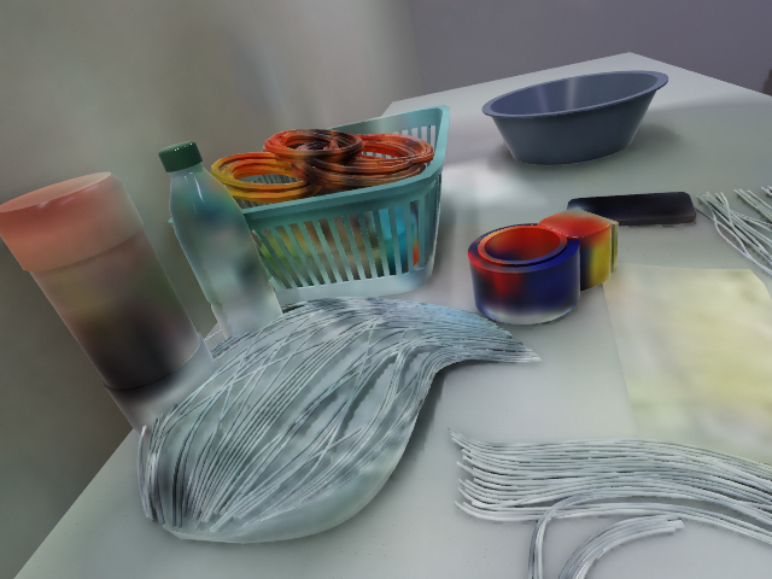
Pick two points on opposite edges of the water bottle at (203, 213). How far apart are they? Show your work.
Actual span ≈ 17.9 cm
Edges: (171, 145), (259, 329)
Apparent span = √((259 - 171)² + (329 - 145)²) = 204 px
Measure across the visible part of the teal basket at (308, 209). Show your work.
Actual span ≈ 19.9 cm
Edges: (253, 232), (440, 194)
Apparent span = √((440 - 253)² + (232 - 194)²) = 191 px
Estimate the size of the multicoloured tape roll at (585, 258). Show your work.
Actual span ≈ 14.6 cm
Edges: (473, 288), (617, 249)
Apparent span = √((617 - 473)² + (288 - 249)²) = 149 px
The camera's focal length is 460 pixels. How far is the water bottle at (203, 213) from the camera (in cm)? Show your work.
Depth = focal length · actual span / apparent span = 460 · 17.9 / 204 = 40.4 cm
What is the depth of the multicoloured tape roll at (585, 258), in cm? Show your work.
Depth = focal length · actual span / apparent span = 460 · 14.6 / 149 = 45.1 cm
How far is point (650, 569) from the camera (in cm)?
23.1
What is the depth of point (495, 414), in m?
0.338
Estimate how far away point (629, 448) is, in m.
0.286
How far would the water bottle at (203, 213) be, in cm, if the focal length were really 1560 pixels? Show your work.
Depth = focal length · actual span / apparent span = 1560 · 17.9 / 204 = 136.9 cm
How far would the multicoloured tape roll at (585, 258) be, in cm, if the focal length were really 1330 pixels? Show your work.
Depth = focal length · actual span / apparent span = 1330 · 14.6 / 149 = 130.3 cm
